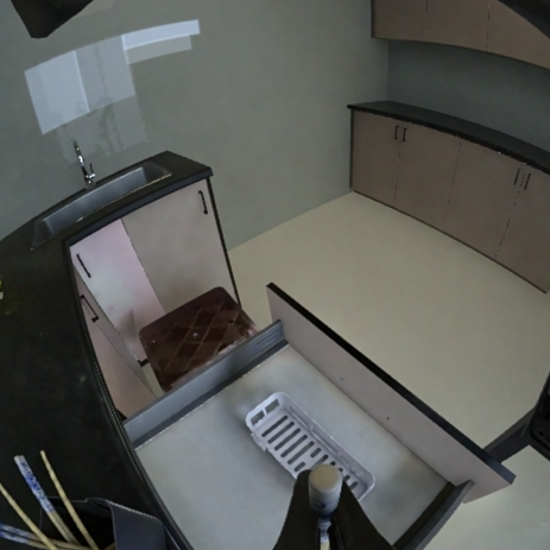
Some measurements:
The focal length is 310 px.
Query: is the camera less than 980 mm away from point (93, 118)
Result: Nope
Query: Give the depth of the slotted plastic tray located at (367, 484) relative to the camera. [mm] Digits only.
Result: 446
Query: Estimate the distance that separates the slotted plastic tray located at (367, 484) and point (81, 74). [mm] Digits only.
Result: 1865
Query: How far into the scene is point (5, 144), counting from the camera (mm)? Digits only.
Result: 986
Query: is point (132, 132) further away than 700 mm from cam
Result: Yep
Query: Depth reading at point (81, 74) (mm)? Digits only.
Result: 1072
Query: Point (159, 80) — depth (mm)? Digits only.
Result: 1338
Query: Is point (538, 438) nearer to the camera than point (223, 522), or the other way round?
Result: point (538, 438)
